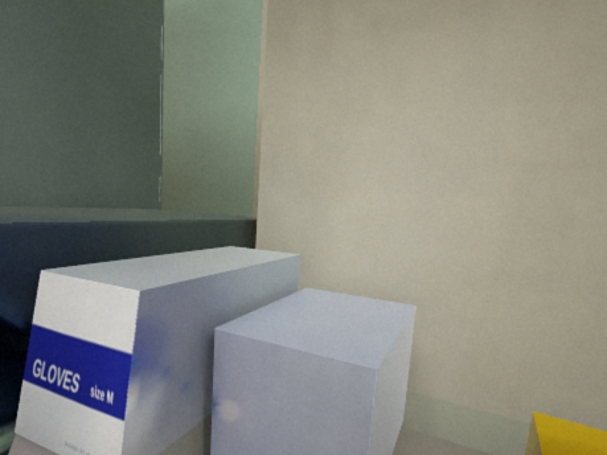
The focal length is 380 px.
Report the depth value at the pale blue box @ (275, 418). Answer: Approx. 20.7cm
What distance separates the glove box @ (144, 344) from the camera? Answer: Approx. 18.2cm
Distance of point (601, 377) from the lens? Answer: Approx. 32.7cm
